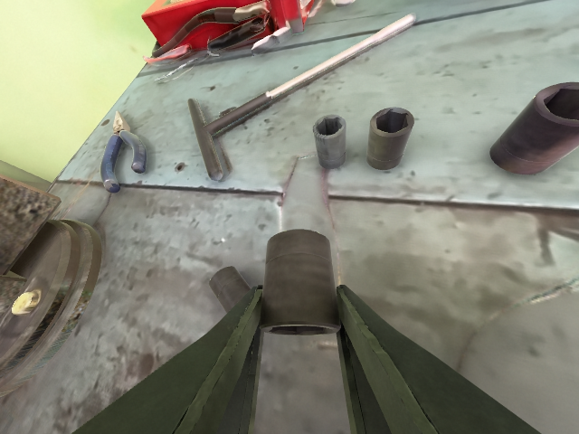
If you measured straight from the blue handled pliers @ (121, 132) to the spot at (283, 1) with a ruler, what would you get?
28.5 centimeters

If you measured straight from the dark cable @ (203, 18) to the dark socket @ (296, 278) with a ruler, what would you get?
41.6 centimeters

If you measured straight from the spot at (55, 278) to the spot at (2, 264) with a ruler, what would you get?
4.2 centimeters

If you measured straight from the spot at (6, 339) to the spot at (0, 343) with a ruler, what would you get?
0.6 centimeters

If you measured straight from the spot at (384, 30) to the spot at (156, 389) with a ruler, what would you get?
34.5 centimeters

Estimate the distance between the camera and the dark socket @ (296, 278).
7.6 centimeters

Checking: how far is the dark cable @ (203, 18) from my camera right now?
30.3 centimeters

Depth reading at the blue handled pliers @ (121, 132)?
28.1 centimeters

